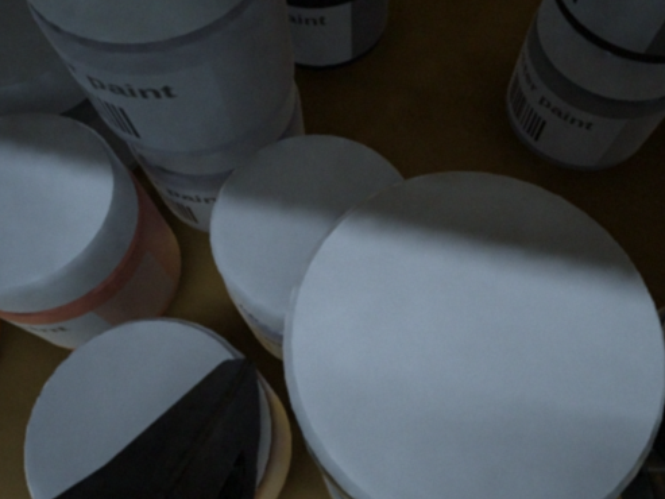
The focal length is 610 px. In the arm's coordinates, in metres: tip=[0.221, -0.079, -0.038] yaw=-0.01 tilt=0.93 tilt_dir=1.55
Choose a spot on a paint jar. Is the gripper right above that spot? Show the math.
Paint jar: pixel (552, 126)
Where the gripper would land: (421, 402)
Gap right in the picture ≈ 0.045 m
Gap up in the picture ≈ 0.085 m
Picture right, in the arm's axes = (cos(yaw), sin(yaw)) = (cos(-0.01), sin(-0.01)) = (1.000, -0.010)
Picture up, in the arm's axes = (-sin(yaw), cos(yaw)) = (0.010, 1.000)
Move = gap right × picture right + gap up × picture up = 0.045 × (1.000, -0.010) + 0.085 × (0.010, 1.000) = (0.046, 0.085) m
Goal = tip + move = (0.221, -0.079) + (0.046, 0.085) = (0.267, 0.006) m
Distance to move = √(0.046² + 0.085²) = 0.097 m
Lined up (within 0.02 m)? 0.097 ≥ 0.02, so no
